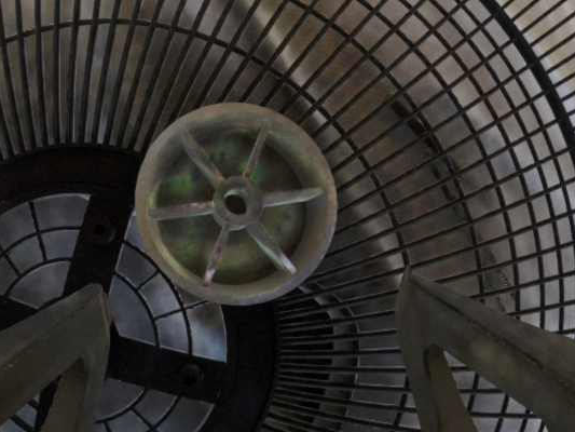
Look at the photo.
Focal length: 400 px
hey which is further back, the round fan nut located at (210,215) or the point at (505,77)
The point at (505,77).
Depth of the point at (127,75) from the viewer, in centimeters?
Roughly 13.8 cm from the viewpoint.
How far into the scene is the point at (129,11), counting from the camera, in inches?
Somewhere near 5.8 in.
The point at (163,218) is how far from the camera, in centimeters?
Around 10.6 cm.
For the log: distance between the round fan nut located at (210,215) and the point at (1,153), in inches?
About 2.9 in.
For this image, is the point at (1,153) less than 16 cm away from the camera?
Yes.
